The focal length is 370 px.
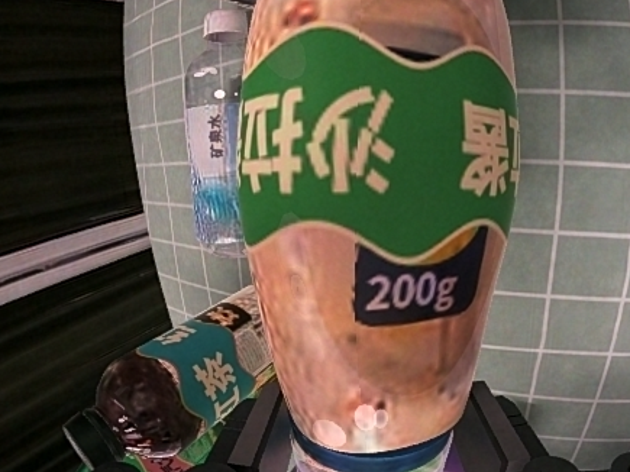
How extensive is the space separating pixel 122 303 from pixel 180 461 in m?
0.481

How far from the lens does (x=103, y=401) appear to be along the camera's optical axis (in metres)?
0.158

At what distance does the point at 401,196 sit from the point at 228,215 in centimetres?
17.4

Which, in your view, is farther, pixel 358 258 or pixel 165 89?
pixel 165 89

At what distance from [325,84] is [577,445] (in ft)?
0.942

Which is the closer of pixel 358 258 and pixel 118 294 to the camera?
pixel 358 258

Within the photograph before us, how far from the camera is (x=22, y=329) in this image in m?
0.449

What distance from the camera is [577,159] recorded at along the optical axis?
0.506 ft

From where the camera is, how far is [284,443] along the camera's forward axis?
88 mm

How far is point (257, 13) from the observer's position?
0.216 feet

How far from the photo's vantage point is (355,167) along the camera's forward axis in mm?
59

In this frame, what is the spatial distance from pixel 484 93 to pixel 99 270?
0.678 meters

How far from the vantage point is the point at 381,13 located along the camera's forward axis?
5.6 cm

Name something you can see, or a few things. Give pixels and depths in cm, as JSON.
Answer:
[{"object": "beige sauce bottle", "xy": [367, 355], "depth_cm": 6.9}, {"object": "dark bottle", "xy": [184, 362], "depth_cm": 18.5}]

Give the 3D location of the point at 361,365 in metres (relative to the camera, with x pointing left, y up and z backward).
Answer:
(-0.009, -0.026, -0.069)

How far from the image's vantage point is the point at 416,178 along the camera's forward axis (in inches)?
2.38

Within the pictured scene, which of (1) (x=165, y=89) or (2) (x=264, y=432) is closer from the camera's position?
(2) (x=264, y=432)

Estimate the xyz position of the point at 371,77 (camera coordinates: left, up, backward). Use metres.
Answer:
(-0.009, 0.027, -0.057)
